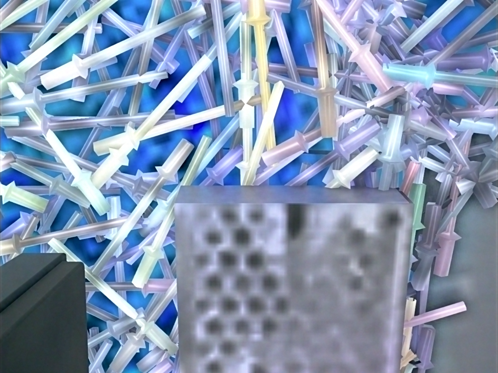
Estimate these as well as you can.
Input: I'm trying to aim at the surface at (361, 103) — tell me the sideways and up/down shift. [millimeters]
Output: right by 13 millimeters; up by 36 millimeters
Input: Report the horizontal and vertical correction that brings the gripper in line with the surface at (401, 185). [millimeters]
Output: right by 22 millimeters; up by 21 millimeters
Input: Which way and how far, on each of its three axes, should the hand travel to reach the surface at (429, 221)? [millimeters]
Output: right by 28 millimeters; up by 13 millimeters; forward by 29 millimeters
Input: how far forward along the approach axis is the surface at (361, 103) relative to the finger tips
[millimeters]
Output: about 27 millimeters
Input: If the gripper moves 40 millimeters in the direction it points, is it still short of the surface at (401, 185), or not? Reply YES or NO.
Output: NO
